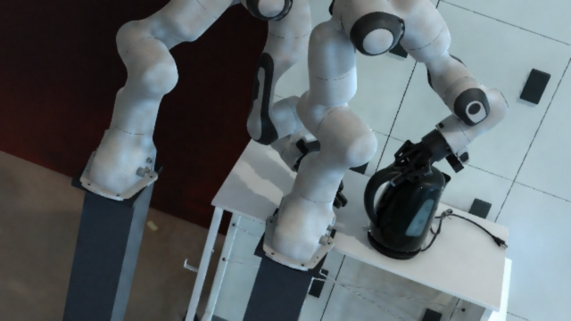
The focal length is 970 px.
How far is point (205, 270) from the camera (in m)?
2.705
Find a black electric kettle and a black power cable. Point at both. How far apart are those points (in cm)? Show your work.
Black electric kettle: at (397, 231), depth: about 250.9 cm
Black power cable: at (445, 215), depth: about 274.8 cm
Offset across the image: about 16.6 cm
Depth offset = 274.8 - 250.9 = 23.9 cm
Total distance = sqrt(offset across the image^2 + depth offset^2) = sqrt(16.6^2 + 23.9^2) = 29.1 cm
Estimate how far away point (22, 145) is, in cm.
376.6
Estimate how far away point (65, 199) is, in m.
3.655
